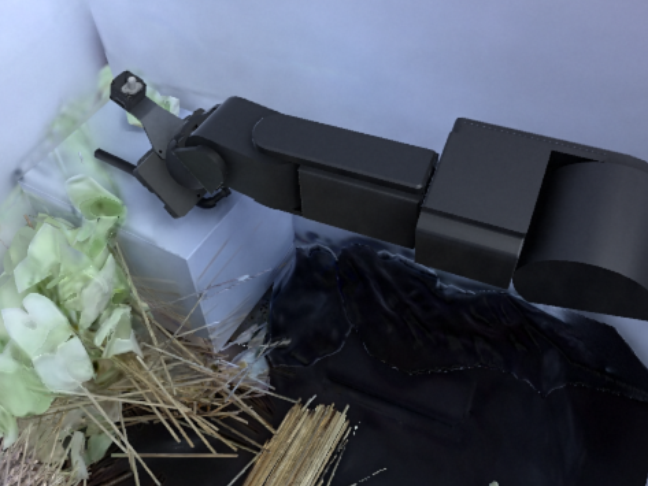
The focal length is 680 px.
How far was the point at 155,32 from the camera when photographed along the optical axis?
0.772 m

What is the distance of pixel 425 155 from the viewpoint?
0.536 metres

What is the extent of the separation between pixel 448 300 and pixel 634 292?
35.0cm

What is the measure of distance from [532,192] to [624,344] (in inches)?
13.88

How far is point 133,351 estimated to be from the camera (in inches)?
27.71

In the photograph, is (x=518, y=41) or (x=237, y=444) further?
(x=237, y=444)

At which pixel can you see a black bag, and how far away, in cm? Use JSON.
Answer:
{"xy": [310, 278], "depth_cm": 87.7}

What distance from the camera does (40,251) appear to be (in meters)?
0.716

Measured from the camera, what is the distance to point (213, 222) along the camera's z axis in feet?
2.375

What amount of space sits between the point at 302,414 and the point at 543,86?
450 mm

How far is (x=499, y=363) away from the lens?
2.759ft

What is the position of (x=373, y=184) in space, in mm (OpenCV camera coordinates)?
(38, -46, 532)

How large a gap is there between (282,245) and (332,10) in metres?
0.352

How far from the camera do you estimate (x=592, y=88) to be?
0.569 metres

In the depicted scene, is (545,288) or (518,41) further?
(518,41)

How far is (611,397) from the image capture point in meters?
0.819

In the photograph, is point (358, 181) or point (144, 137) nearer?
point (358, 181)

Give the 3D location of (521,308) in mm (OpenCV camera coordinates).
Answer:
(231, 77, 815)
